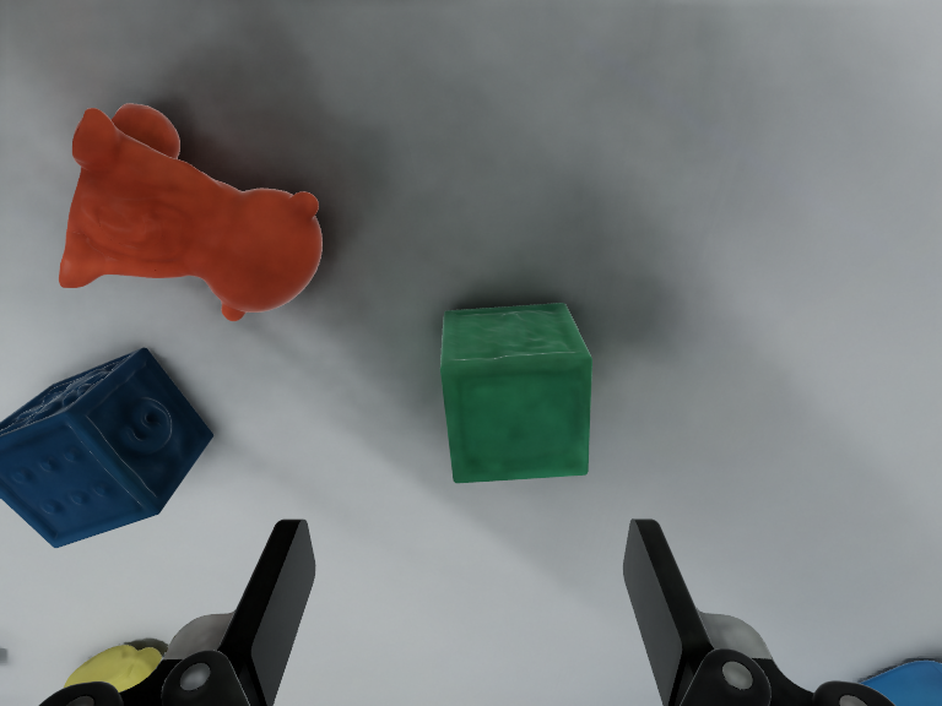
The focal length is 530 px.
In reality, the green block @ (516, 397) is 5.4 cm wide.
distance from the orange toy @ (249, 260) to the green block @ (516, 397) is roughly 10.7 cm
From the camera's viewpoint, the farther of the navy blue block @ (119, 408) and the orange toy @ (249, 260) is the navy blue block.
